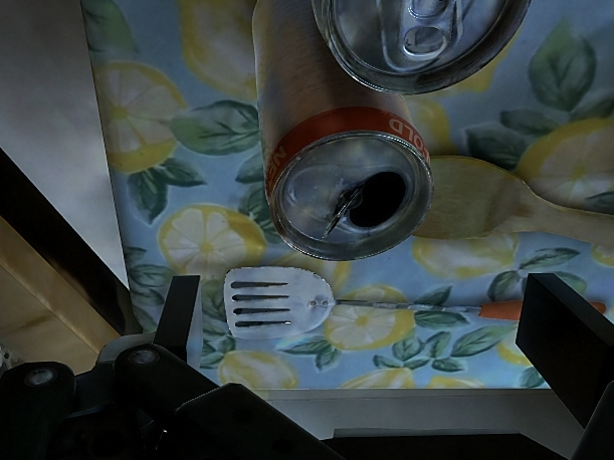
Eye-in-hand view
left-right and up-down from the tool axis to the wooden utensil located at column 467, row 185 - right by 4.3 in / down by 1.2 in
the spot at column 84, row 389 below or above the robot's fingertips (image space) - below
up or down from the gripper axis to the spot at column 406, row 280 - down
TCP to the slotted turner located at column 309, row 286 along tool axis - 9.8 in
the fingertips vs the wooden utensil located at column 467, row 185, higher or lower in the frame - lower
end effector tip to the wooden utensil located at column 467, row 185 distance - 9.6 in
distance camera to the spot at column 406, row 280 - 17.7 in
